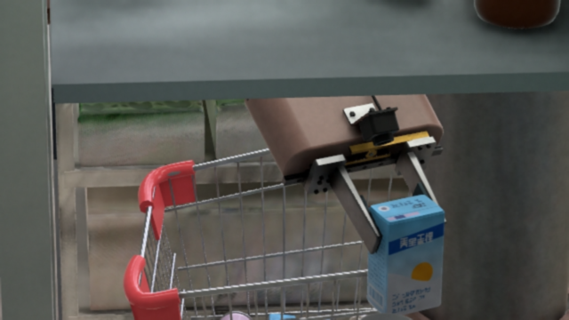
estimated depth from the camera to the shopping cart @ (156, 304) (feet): 8
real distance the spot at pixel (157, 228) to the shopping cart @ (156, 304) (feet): 1
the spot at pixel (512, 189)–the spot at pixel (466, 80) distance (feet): 2
